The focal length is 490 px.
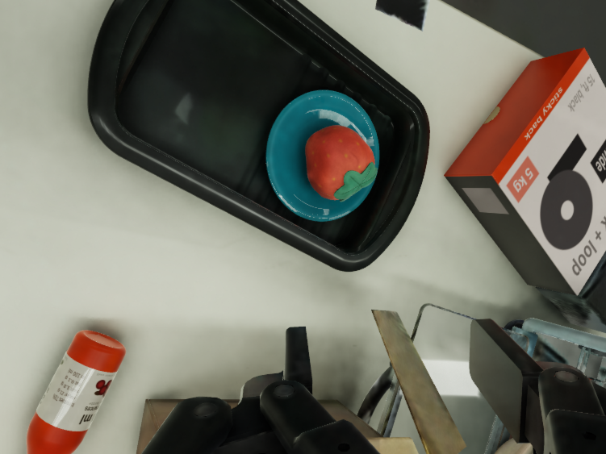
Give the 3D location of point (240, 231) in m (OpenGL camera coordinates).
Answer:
(-0.046, -0.004, -0.365)

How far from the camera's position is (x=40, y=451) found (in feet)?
0.945

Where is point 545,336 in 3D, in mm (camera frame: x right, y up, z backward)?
(232, -105, -469)

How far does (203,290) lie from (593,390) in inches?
11.00

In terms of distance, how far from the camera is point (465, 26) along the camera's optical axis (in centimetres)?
44.6

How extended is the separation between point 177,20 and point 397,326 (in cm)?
26.9

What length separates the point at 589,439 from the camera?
93 millimetres

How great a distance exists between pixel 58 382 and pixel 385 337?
0.209 metres

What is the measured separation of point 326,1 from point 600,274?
1.195 ft

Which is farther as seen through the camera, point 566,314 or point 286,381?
point 566,314

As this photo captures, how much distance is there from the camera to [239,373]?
37.4 centimetres

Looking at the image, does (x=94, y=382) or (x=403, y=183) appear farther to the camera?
(x=403, y=183)

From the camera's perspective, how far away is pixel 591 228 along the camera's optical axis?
462mm

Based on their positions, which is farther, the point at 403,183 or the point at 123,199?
the point at 403,183

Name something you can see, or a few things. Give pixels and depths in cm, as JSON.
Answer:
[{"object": "red bottle", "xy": [75, 401], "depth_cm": 29.1}, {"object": "stuffed strawberry", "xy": [332, 167], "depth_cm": 34.2}]

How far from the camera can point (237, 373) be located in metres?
0.373

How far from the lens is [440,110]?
0.441m

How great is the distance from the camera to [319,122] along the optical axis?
1.231 ft
